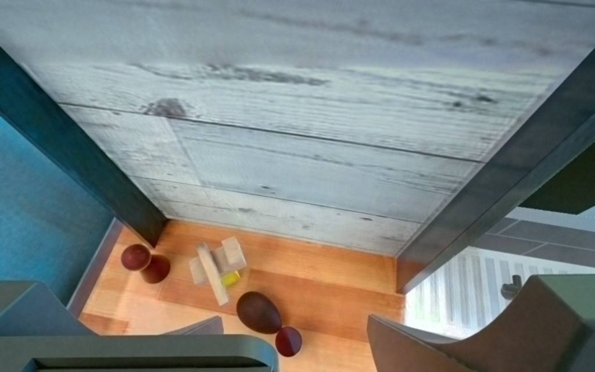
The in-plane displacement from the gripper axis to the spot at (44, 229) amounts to 32 cm to the left and 9 cm down.
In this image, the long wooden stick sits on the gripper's left.
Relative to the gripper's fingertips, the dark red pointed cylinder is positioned 1 cm to the left, 14 cm down and 9 cm forward.
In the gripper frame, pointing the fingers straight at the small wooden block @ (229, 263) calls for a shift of 7 cm to the left and 8 cm down.
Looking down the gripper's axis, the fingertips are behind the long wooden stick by 15 cm.
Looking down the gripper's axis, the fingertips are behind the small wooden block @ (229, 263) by 14 cm.
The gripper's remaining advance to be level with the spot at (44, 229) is 22 cm.
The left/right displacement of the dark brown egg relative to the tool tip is 3 cm to the left.
